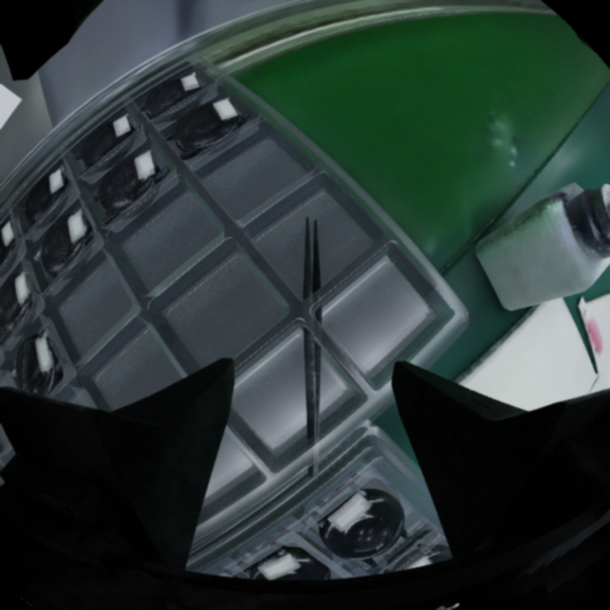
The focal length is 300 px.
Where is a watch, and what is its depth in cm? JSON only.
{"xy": [377, 509], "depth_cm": 12.2}
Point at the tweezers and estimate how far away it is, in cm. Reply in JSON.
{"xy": [312, 413], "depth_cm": 13.6}
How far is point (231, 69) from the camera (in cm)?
20.5
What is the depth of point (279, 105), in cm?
20.8
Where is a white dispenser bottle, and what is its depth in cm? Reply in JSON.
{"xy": [526, 256], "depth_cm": 13.6}
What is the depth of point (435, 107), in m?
0.216
